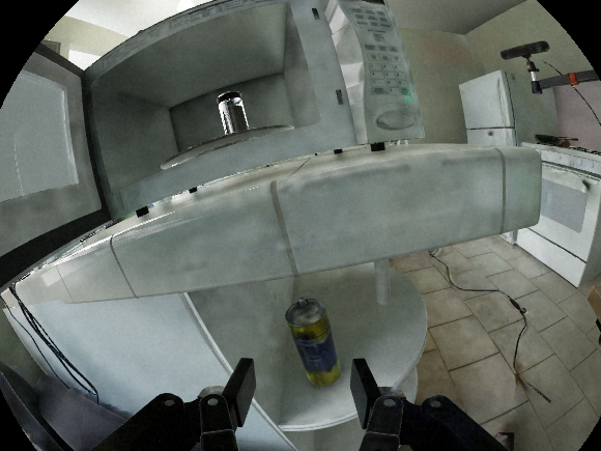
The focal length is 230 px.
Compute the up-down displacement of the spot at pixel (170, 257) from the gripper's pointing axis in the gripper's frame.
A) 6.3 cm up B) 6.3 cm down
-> A
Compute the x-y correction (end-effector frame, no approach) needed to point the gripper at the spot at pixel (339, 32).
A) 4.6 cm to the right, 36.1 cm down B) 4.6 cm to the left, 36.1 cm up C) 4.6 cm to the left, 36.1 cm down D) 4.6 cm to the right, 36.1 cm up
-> D
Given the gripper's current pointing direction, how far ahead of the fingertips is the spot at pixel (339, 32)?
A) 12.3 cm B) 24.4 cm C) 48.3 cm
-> A
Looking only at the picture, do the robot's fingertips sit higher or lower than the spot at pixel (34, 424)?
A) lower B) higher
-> B
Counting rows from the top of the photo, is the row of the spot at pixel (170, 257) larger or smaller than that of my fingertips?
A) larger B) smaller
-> B
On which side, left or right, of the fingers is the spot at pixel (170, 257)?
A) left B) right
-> A
